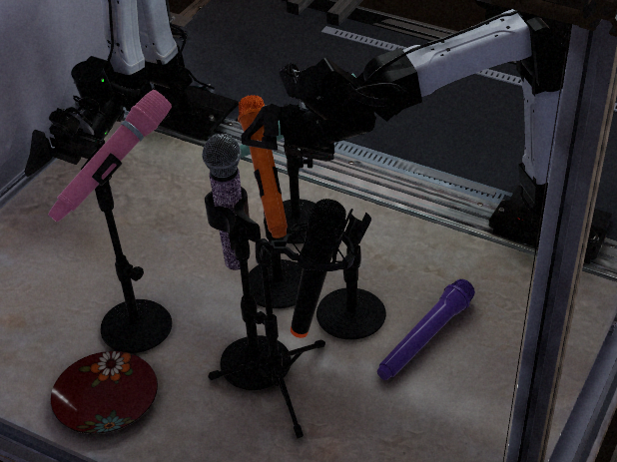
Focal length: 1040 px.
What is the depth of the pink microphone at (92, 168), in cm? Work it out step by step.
Real size: about 23.3 cm
Edge pixels: (48, 213), (164, 97)
Apparent size = sqrt((164 - 48)^2 + (213 - 97)^2) = 164 px
Depth = focal length * real size / apparent size = 1040 * 23.3 / 164 = 147.8 cm
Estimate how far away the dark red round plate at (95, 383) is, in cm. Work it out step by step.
Real size: about 16.1 cm
Edge pixels: (50, 405), (156, 379)
Apparent size = sqrt((156 - 50)^2 + (405 - 379)^2) = 109 px
Depth = focal length * real size / apparent size = 1040 * 16.1 / 109 = 153.6 cm
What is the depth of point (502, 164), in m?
2.020
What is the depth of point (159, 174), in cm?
199.2
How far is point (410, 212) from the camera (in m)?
1.923
